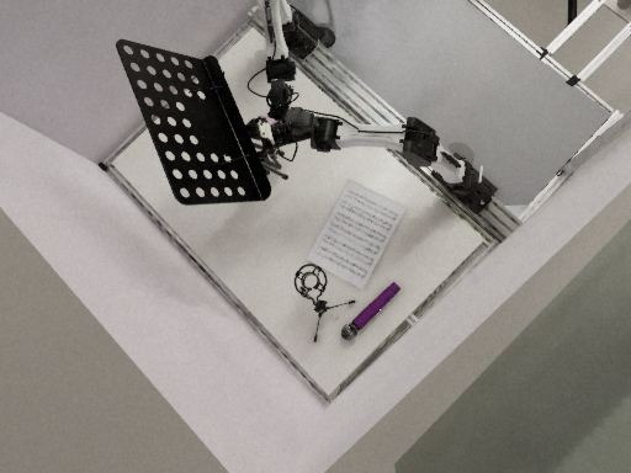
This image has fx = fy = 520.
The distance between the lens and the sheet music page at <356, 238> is 171cm.
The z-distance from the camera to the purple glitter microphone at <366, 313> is 163cm.
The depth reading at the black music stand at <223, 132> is 125cm.
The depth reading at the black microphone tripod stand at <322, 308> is 150cm.
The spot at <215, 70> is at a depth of 130cm.
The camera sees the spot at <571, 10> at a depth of 243cm.
